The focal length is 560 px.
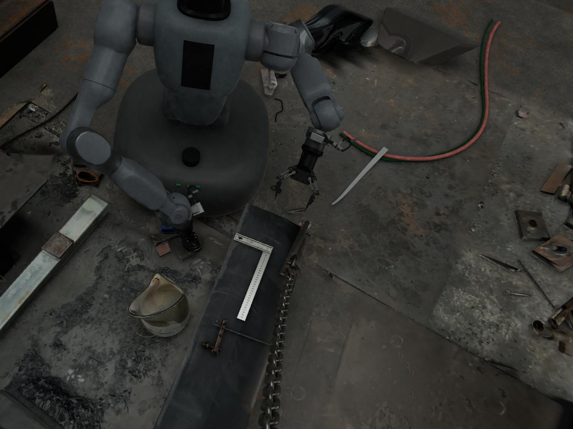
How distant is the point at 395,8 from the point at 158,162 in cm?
152.7

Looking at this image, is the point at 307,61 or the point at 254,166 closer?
the point at 307,61

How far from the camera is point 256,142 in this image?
197.7 centimetres

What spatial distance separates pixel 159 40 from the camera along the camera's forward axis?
1.449m

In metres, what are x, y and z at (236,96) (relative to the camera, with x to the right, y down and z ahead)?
(-0.185, -0.433, 2.048)

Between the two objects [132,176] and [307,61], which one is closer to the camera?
[132,176]

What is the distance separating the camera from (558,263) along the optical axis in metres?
2.261

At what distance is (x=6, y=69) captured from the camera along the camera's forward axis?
2.197 m

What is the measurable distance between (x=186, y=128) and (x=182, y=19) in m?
0.563

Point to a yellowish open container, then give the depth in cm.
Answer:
(168,300), 183.8 cm

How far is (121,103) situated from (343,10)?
45.32 inches

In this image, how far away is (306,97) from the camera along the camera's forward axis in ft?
5.594

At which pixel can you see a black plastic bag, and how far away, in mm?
(342, 19), 2523 mm

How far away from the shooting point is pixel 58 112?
216.4cm

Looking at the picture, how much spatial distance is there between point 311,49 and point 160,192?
0.687 m

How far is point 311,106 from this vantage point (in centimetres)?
169.5

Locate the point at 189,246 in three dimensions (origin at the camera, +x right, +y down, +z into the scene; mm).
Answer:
(-346, 114, 1984)

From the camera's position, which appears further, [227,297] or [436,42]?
[436,42]

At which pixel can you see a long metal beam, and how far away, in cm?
(85, 216), 192.6 cm

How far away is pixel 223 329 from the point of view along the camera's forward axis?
62.78 inches

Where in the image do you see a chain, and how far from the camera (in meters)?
[274, 358], 0.997 meters
